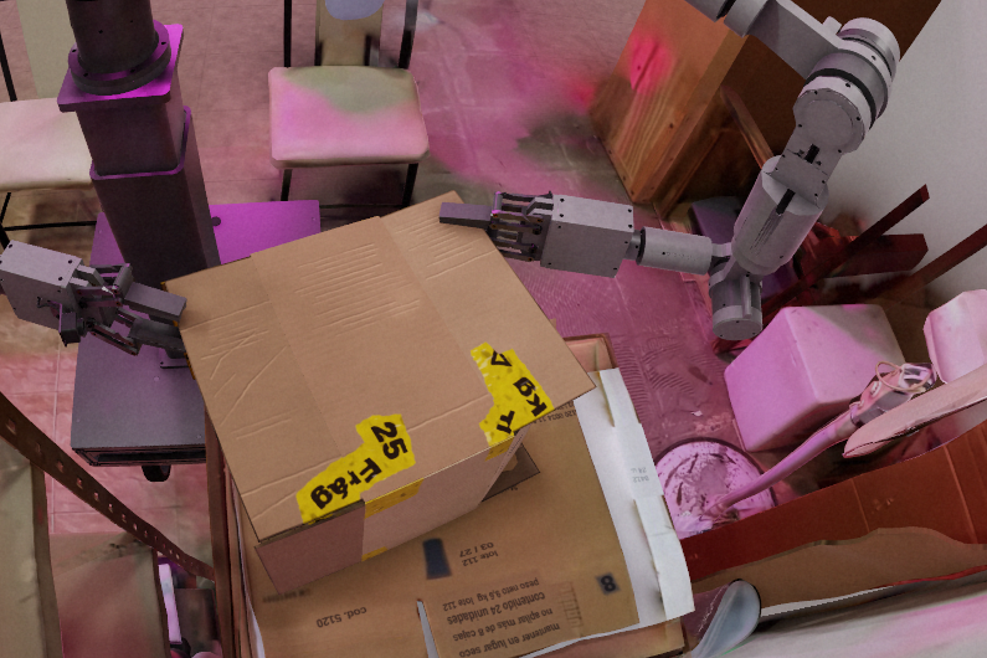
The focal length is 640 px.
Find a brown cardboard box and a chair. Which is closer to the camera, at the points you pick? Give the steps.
Brown cardboard box: at (332, 446), depth ≈ 56.1 cm
Chair: at (310, 112), depth ≈ 167.9 cm
Depths: 56.1 < 167.9
Closer to the camera: brown cardboard box
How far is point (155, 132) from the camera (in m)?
0.747
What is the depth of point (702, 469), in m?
1.763
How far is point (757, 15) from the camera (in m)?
0.479
